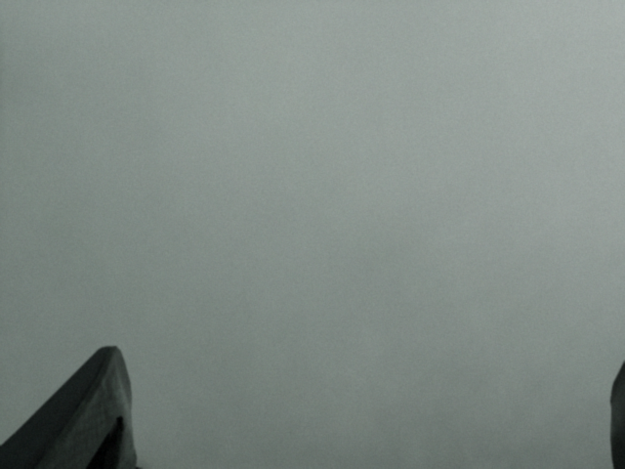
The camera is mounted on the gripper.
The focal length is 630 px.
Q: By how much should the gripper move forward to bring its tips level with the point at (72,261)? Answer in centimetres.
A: 20.8
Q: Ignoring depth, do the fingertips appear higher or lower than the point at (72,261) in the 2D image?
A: lower
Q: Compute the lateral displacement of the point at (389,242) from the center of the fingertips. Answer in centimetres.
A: 3.5 right
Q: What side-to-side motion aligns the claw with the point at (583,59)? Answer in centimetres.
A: 14.5 right
